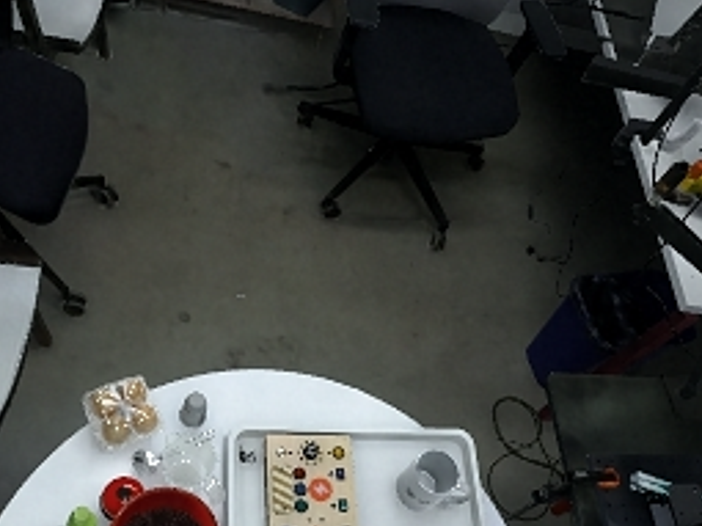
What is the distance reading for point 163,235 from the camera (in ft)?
7.60

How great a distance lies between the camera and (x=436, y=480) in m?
1.27

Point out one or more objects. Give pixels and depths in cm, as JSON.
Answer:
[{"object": "desk chair", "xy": [436, 48], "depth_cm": 240.8}, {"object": "guest chair", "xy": [31, 28], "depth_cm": 196.4}]

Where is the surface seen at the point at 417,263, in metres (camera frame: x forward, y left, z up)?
(2.532, -0.227, -0.009)

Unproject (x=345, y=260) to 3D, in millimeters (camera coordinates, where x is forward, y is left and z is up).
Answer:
(2454, 19, 0)

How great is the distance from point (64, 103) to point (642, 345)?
5.256 ft

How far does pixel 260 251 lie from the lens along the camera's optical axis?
2379 millimetres

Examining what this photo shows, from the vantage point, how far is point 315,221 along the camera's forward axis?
251.3 cm

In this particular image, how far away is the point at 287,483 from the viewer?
1.17 meters

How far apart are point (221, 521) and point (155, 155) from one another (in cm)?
160.8

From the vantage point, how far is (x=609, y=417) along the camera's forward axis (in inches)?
50.76

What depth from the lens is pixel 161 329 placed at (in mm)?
2127

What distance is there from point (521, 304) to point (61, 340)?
4.915ft

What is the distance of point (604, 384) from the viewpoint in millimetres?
1328

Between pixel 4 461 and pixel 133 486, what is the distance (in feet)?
2.92
